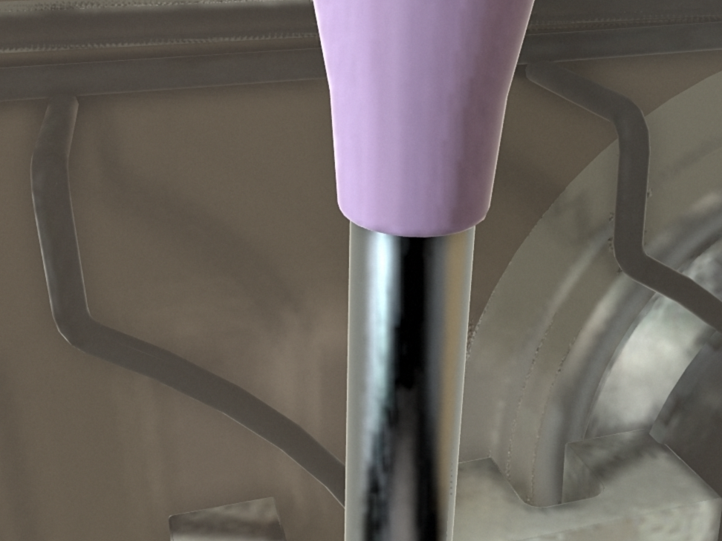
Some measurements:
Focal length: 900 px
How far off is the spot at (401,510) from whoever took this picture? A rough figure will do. approx. 4 inches
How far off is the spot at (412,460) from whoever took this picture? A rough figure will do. approx. 4 inches
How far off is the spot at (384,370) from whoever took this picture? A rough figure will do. approx. 4 inches
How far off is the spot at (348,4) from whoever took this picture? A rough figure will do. approx. 3 inches
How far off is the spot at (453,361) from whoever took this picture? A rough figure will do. approx. 4 inches
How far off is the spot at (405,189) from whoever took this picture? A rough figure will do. approx. 3 inches
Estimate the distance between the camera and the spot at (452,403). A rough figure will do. approx. 4 inches
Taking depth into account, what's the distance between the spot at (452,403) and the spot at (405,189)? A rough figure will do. approx. 1 inch
